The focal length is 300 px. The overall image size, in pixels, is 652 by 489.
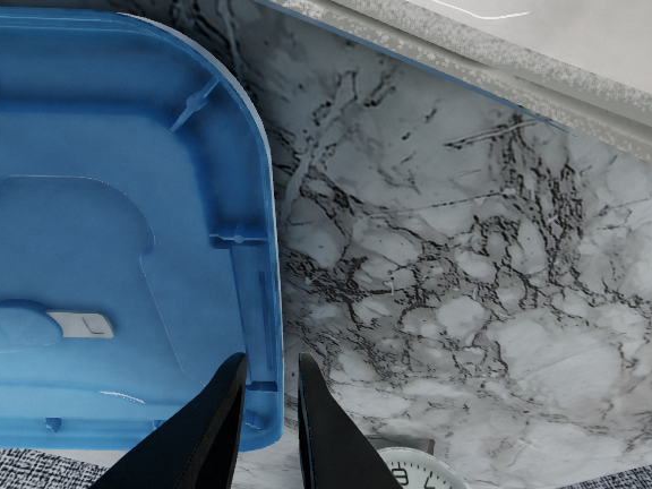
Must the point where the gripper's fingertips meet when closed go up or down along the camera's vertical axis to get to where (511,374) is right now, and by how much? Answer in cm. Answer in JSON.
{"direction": "down", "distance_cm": 2.7}

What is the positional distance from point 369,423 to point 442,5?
24.4 centimetres

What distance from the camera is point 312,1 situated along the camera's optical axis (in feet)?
0.236

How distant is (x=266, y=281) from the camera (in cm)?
12.7

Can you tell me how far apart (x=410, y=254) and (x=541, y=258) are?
5.7cm

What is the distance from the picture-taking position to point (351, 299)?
0.485 feet

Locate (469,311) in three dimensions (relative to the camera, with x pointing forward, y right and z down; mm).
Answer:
(157, 70, 34)

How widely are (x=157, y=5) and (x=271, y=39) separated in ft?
0.102

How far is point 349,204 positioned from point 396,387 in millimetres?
139

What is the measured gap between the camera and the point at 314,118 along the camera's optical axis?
0.320 feet

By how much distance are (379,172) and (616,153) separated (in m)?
0.080

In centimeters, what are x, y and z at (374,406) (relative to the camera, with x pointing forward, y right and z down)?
(21.1, 3.2, 11.3)

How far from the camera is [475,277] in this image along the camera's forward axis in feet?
0.471

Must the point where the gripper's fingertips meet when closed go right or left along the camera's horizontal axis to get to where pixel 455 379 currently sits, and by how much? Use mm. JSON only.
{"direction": "right", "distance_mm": 102}

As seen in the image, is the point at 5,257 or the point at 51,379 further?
the point at 51,379

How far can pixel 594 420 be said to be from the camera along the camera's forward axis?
232mm

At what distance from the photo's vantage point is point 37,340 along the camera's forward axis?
0.138 meters

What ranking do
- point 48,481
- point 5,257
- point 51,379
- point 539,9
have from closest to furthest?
point 539,9
point 5,257
point 51,379
point 48,481

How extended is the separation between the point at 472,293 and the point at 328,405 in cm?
9.4

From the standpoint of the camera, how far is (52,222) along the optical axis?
0.105 m

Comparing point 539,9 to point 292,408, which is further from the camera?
point 292,408

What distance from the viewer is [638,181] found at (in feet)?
0.391

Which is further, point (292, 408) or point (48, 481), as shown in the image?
point (48, 481)

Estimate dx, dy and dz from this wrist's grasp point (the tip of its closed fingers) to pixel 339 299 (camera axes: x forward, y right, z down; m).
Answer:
(0.018, 0.029, -0.025)

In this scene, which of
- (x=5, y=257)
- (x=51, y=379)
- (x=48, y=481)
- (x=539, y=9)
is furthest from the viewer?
(x=48, y=481)

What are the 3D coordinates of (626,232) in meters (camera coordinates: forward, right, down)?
(0.133, 0.120, -0.005)

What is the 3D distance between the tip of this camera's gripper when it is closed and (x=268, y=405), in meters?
0.094
